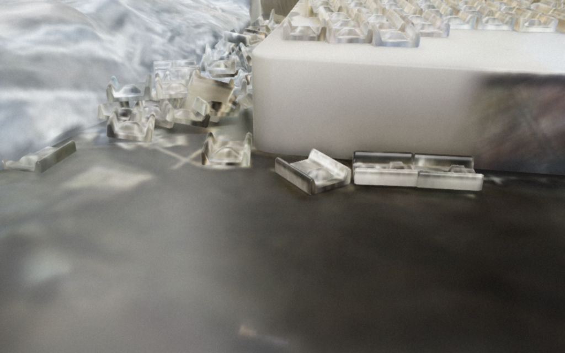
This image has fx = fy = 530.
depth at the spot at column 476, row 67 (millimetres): 132
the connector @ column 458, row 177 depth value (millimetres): 130
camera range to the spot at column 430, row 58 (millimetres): 140
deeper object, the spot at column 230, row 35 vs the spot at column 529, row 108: spot at column 230, row 35
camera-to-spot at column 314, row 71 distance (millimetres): 139
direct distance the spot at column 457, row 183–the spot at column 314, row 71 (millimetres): 46
